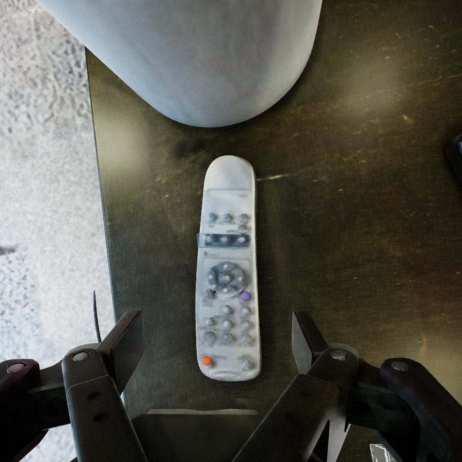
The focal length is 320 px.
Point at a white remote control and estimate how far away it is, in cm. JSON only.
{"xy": [218, 349], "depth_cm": 23.8}
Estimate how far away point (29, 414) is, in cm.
10.2
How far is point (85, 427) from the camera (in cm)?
7.3
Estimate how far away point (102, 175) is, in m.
0.277
